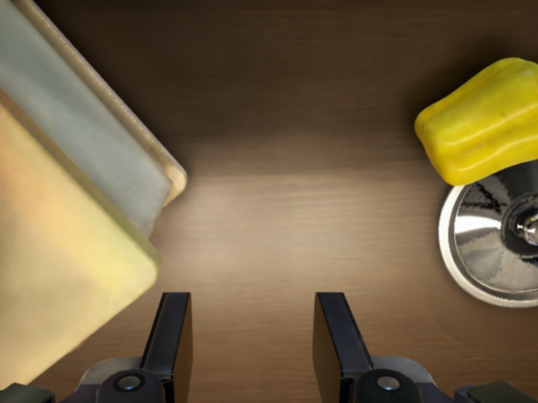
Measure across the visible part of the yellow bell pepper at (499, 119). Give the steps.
True span ≈ 4.6 cm
Endpoints: (482, 70), (515, 164)
Span in the image = √((515 − 482)² + (164 − 70)²) = 100 px
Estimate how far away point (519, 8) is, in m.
0.245
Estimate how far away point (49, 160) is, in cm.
15.1
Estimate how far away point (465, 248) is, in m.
0.279
